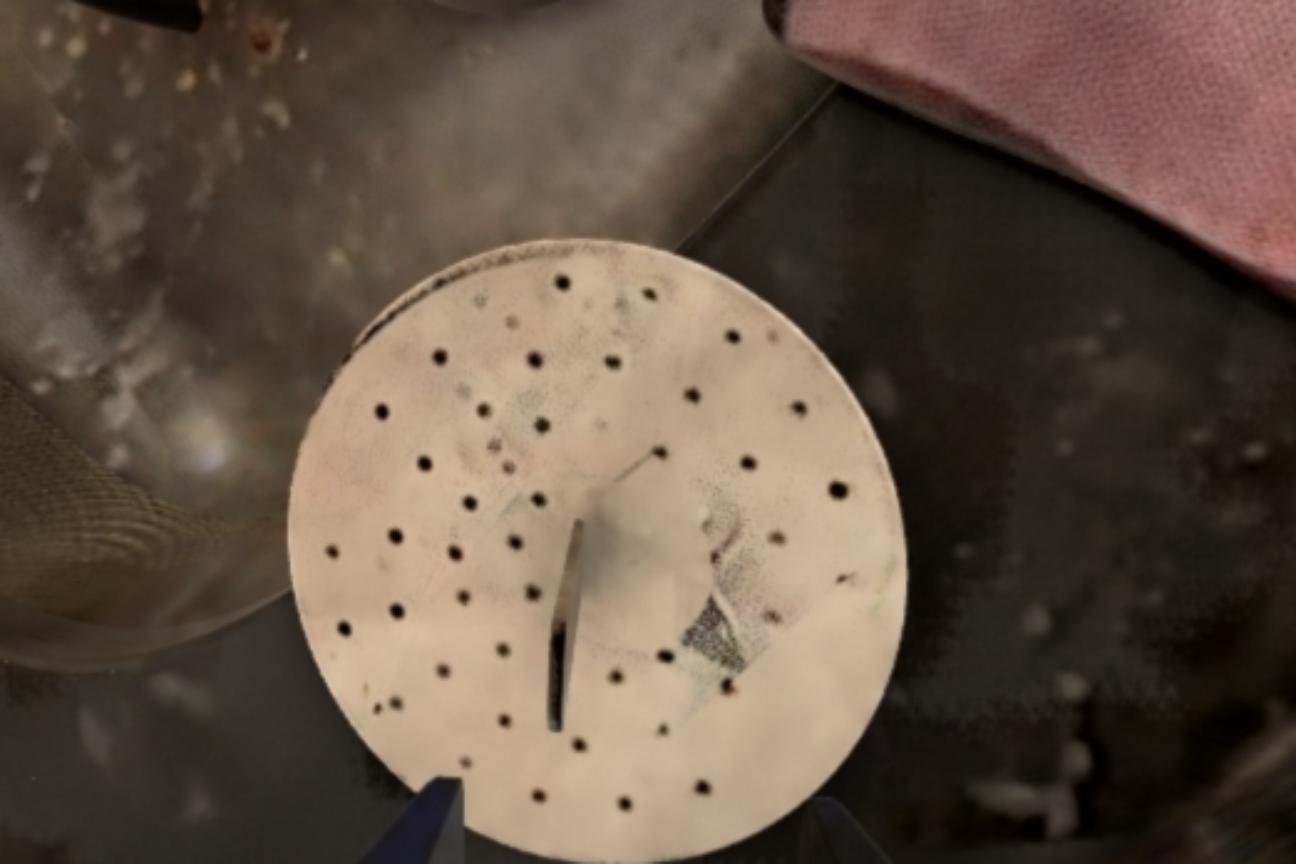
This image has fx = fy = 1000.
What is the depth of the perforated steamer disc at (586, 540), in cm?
18.5
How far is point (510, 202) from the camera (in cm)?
29.7
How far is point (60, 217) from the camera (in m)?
0.331
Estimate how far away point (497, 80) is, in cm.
29.6
